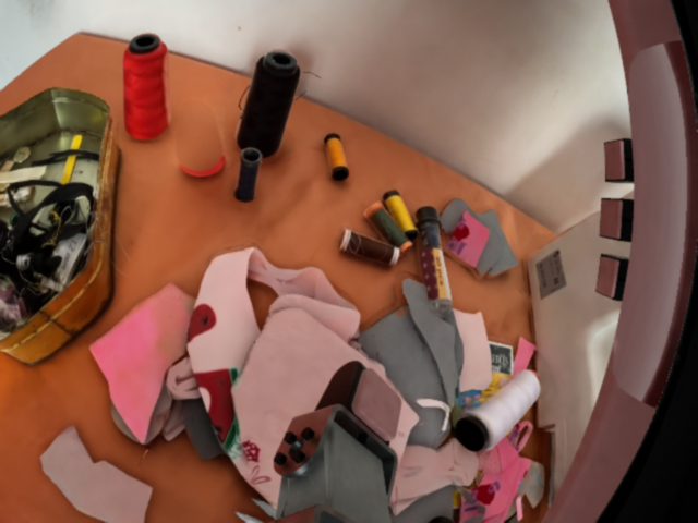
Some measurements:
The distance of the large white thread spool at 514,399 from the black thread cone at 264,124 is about 349 mm.
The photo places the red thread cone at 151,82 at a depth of 229 mm.
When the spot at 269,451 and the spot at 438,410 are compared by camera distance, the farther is the spot at 438,410.
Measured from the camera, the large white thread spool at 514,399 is 266 mm away.
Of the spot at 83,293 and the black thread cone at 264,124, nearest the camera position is the spot at 83,293.
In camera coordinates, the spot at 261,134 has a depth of 301 mm.
